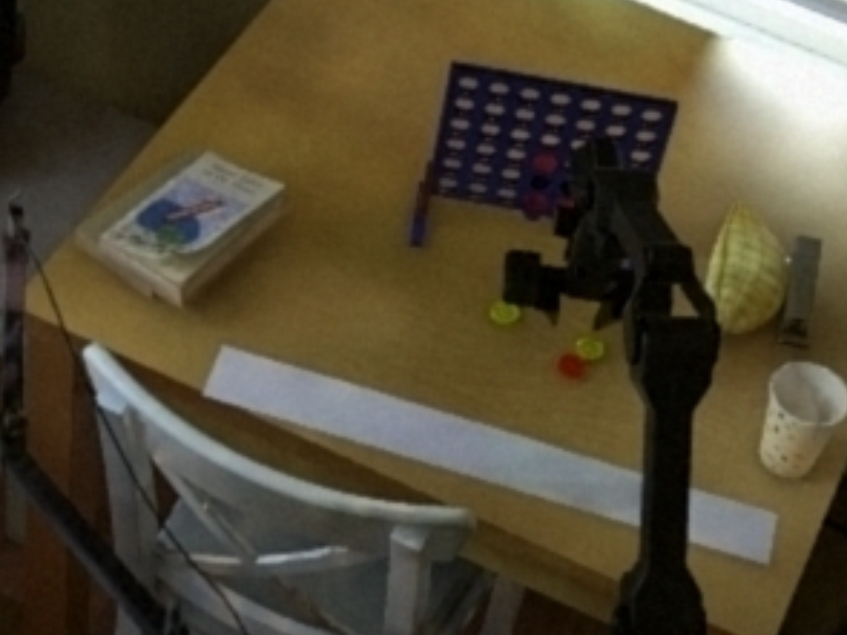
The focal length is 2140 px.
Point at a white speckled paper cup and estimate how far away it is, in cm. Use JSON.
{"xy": [808, 389], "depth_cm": 236.1}
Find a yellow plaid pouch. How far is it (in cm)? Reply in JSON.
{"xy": [747, 245], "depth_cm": 254.6}
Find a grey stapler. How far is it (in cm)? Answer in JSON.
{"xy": [802, 274], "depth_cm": 251.9}
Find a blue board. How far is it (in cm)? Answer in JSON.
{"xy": [592, 93], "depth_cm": 239.6}
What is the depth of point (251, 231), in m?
2.419
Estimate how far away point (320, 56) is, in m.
2.716
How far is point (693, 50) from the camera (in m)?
2.846
